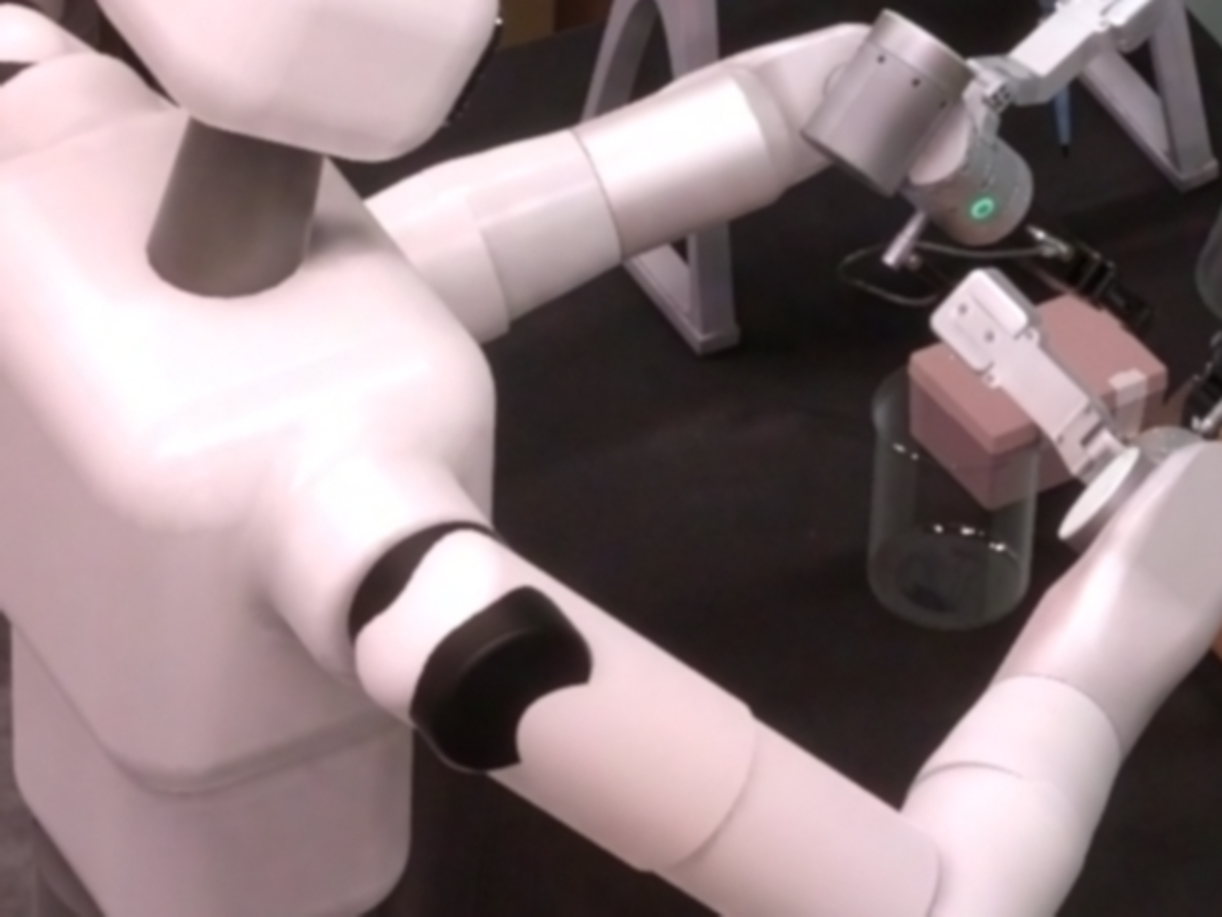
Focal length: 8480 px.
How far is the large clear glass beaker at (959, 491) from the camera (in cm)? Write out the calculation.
True size ~ 8.7 cm
Edges: (872, 489), (1035, 494)
Size in the image = sqrt((1035 - 872)**2 + (494 - 489)**2) = 163 px
Distance from the camera = focal length * true size / size in the image = 8480 * 8.7 / 163 = 452.6 cm
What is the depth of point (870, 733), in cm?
445.4
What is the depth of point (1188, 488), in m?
4.179
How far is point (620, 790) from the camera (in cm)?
384.5
